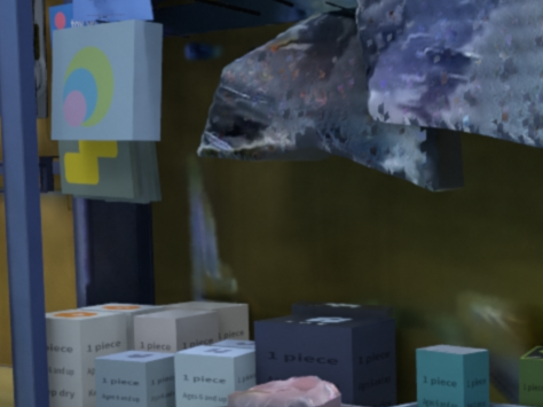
the patterned package located at <529, 39> camera depth ... 934 mm
larger camera distance point <150, 253> or point <171, 357> ... Point <150, 253>
point <187, 322> z-depth ... 1273 mm
true distance point <339, 357> to the patterned package located at <529, 39> ... 420 mm
